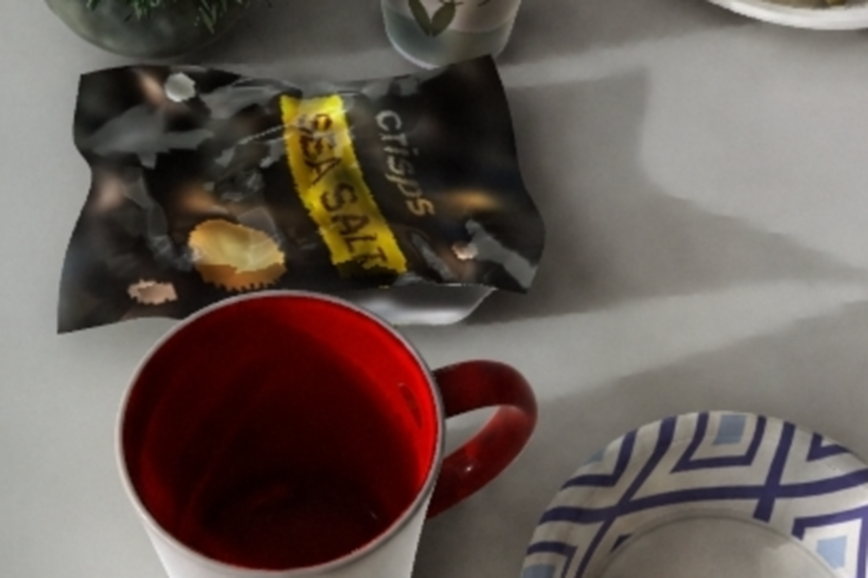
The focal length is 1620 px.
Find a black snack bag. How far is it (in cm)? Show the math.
Pixel: (403, 204)
Endpoints: (86, 198), (524, 186)
Span in pixels = sqrt((524 - 86)^2 + (198 - 186)^2) = 438 px
True span: about 15.8 cm
Depth = focal length * true span / span in pixels = 1620 * 15.8 / 438 = 58.4 cm
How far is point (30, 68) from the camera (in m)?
0.639
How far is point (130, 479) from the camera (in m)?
0.438
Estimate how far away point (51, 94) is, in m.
0.634
